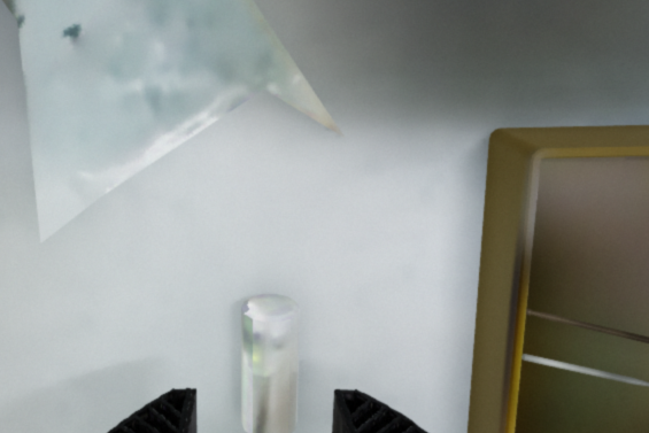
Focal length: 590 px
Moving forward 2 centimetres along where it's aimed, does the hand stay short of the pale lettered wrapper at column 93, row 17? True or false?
True
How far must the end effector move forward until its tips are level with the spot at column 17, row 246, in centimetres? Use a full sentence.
The forward offset of the spot at column 17, row 246 from the gripper's fingertips along the gripper's pointing direction is 3.4 centimetres.
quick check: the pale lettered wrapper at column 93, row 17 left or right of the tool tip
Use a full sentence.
Relative to my fingers, the pale lettered wrapper at column 93, row 17 is on my left.
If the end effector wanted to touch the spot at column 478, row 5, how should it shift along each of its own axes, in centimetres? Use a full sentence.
Move the gripper 5.8 centimetres to the right, 10.7 centimetres up and 3.4 centimetres forward.
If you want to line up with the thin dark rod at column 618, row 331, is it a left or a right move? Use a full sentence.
Horizontally, the thin dark rod at column 618, row 331 is offset from the gripper to the right.
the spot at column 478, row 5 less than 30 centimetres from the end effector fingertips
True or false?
True
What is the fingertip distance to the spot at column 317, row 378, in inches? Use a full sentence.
The distance separating the spot at column 317, row 378 from the fingertips is 1.5 inches.
